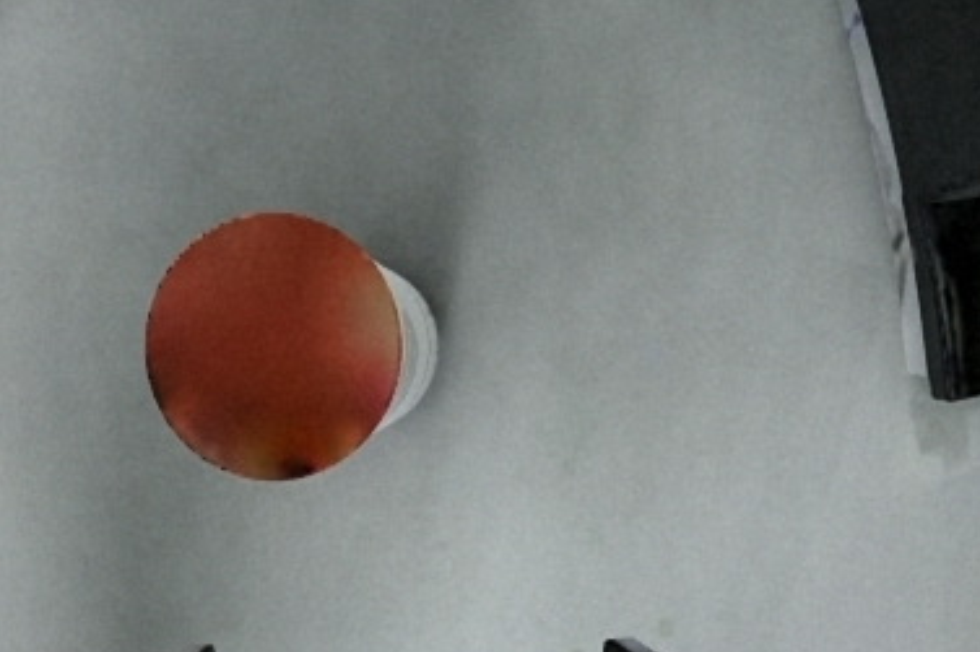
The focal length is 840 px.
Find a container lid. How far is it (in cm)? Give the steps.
Location: (230, 346)
Edge pixels: (181, 254), (366, 438)
Apparent size = sqrt((366 - 181)**2 + (438 - 254)**2) = 261 px
Physical size ~ 7.5 cm
Depth = focal length * physical size / apparent size = 840 * 7.5 / 261 = 24.1 cm
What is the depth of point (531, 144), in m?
0.354
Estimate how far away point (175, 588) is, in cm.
37.8
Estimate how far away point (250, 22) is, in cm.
37.8
